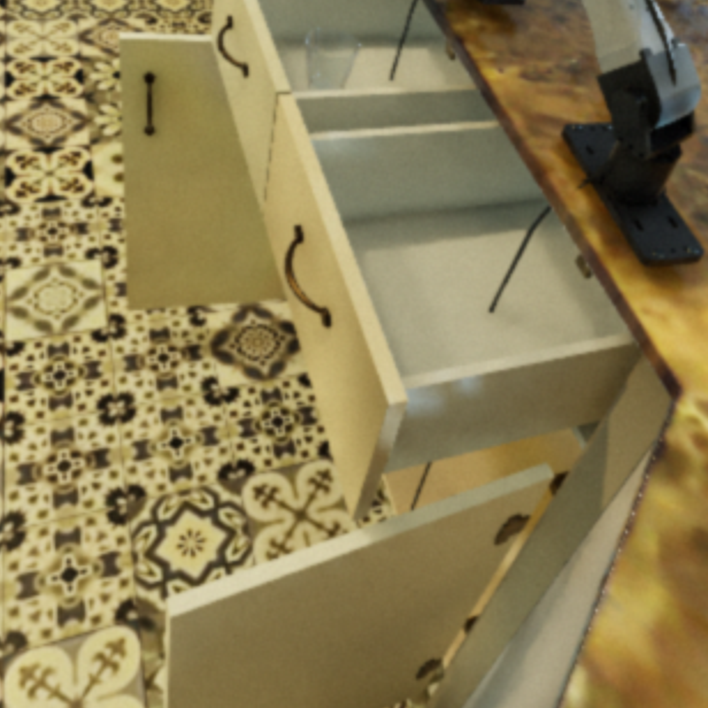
Prompt: Determine the additional camera distance of the spot at (109, 99) over the spot at (281, 481).
Response: The distance from the camera to the spot at (109, 99) exceeds that to the spot at (281, 481) by 0.56m.

Prompt: Of the two, the spot at (33, 208) and the spot at (681, 60), which one is farther back?
Response: Between the spot at (33, 208) and the spot at (681, 60), the greater distance from the camera belongs to the spot at (33, 208).

Prompt: If you measured from the camera, would the spot at (159, 106) or the spot at (704, 309) be closer?
Response: Depth-wise, of the spot at (159, 106) and the spot at (704, 309), the nearer is the spot at (704, 309).

Prompt: Calculate the distance from the spot at (704, 309) to the spot at (681, 60).
Response: The direct distance between the spot at (704, 309) and the spot at (681, 60) works out to 0.23m.

Prompt: Report the point-to-point distance between the spot at (159, 106) and the spot at (281, 481).
Response: Measured point to point, the spot at (159, 106) and the spot at (281, 481) are 0.76m apart.

Prompt: Find the depth of the spot at (421, 99).
Response: From the lens, the spot at (421, 99) is about 1.00m away.

Prompt: What's the as-the-crow-flies distance from the spot at (33, 208) to the spot at (109, 99)?
Response: Measured point to point, the spot at (33, 208) and the spot at (109, 99) are 0.45m apart.

